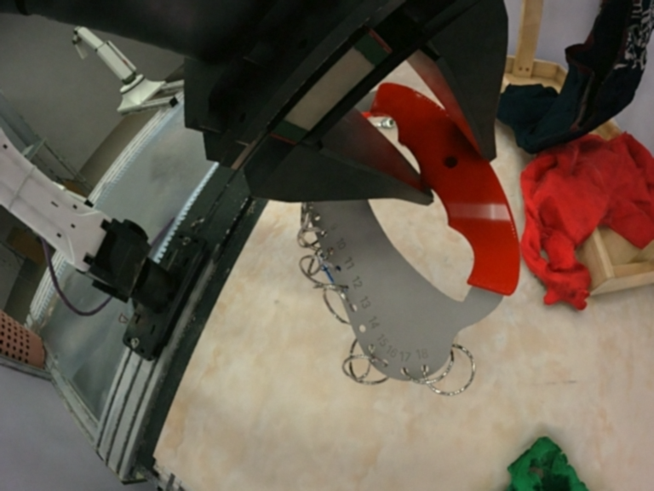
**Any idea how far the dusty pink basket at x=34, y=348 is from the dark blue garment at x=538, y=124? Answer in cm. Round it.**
approx 99 centimetres

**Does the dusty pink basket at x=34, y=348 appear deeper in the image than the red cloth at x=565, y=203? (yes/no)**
yes

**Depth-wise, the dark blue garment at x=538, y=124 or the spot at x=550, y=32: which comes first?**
The dark blue garment at x=538, y=124 is nearer the lens.

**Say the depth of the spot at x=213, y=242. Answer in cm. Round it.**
Roughly 42 centimetres.

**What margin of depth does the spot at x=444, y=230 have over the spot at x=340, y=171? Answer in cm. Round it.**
The spot at x=444, y=230 sits 27 centimetres further back.

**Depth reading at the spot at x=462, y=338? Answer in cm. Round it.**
The spot at x=462, y=338 sits about 28 centimetres away.

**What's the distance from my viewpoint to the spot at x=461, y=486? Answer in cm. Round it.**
20 centimetres, roughly.

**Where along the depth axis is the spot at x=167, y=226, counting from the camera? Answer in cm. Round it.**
I'd say 45 centimetres.

